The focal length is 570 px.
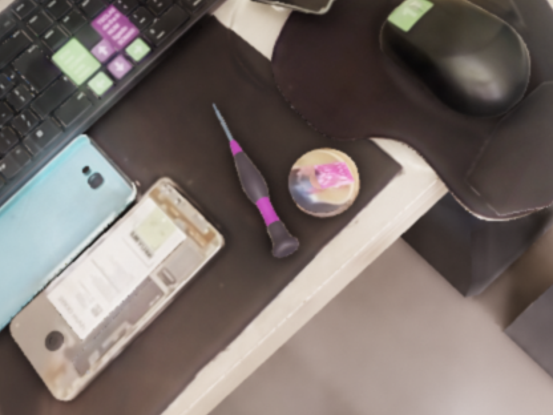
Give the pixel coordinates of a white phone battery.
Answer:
(109,261)

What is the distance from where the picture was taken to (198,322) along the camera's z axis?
358 millimetres

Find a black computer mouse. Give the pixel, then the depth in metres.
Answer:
[473, 44], 0.342 metres

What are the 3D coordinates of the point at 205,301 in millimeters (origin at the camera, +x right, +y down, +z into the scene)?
(-45, 60, 362)

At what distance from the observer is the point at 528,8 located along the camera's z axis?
38.6 cm

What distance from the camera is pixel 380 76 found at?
1.282ft

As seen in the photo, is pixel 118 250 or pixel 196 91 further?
pixel 196 91

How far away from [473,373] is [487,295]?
142mm

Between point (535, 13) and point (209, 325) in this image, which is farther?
point (535, 13)

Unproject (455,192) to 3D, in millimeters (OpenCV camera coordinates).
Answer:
(111, -10, 351)

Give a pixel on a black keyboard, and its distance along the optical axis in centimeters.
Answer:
[3, 135], 41.5 centimeters

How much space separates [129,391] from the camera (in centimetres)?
35.2

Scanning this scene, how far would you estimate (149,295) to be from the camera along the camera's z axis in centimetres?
36.3

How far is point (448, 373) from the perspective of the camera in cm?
102.6

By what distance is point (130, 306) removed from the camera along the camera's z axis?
0.363 meters

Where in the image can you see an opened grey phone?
(68,362)

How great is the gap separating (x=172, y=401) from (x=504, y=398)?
2.699 feet

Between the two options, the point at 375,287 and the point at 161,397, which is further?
the point at 375,287

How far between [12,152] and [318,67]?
0.231 meters

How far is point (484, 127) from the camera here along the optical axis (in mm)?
362

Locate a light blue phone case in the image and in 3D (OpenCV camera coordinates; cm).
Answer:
[21, 241], at (-18.2, 2.4, 40.4)

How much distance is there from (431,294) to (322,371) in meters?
0.252
